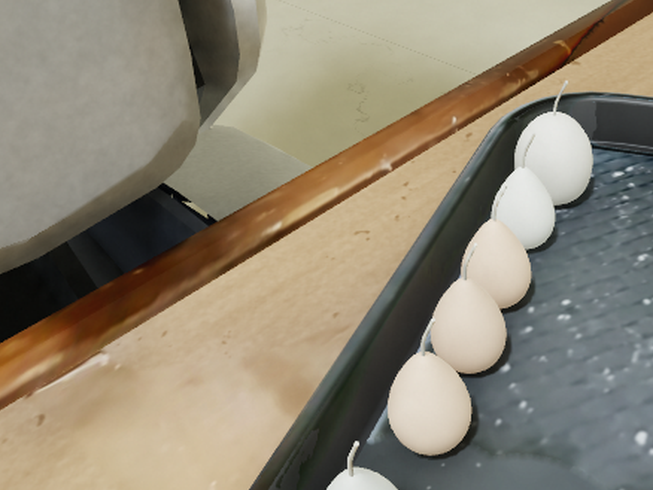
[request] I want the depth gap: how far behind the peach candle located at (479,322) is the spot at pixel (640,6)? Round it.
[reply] 21 cm
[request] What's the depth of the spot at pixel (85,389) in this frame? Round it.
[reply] 27 cm
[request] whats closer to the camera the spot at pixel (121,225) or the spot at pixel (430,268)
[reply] the spot at pixel (430,268)
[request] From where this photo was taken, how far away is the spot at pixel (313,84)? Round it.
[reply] 164 cm
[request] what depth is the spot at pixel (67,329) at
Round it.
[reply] 28 cm
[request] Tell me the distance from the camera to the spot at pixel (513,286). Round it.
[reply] 25 cm
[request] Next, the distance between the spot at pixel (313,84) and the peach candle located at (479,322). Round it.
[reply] 147 cm
